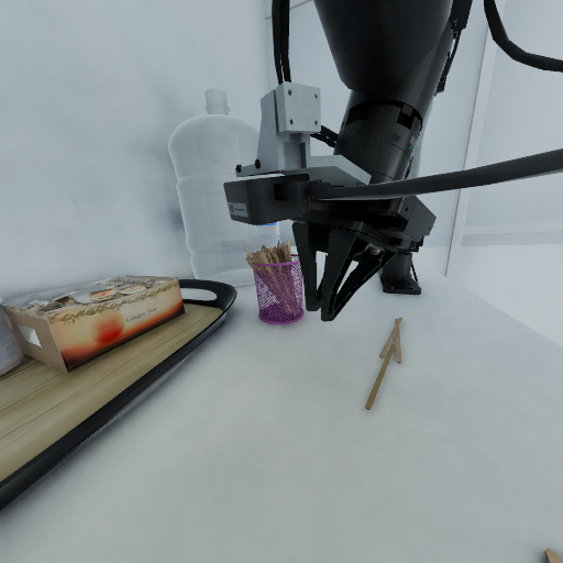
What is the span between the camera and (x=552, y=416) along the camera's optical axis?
0.152 m

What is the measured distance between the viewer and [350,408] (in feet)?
0.556

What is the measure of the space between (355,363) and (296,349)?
0.072m

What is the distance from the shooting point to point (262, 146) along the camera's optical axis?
0.097 meters

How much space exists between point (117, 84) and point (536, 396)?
0.792 m

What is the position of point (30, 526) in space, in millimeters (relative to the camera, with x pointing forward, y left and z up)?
(112, 142, -139)

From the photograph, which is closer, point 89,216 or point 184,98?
point 89,216

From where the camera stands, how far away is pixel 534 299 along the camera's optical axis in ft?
3.506

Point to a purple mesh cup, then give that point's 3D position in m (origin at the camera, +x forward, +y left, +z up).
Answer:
[274,320], at (0.316, 0.011, -0.062)

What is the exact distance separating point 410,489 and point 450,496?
0.020m

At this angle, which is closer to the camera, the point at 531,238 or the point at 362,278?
the point at 362,278

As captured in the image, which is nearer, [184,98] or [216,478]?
[216,478]

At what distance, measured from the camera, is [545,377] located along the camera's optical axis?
186mm

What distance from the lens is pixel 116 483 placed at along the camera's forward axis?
0.424 feet

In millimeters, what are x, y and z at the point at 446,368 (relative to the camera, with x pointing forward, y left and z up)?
(205, -171, -90)

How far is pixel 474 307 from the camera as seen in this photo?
0.332 metres

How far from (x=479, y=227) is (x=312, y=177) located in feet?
4.541

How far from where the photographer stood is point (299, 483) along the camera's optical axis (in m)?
0.123
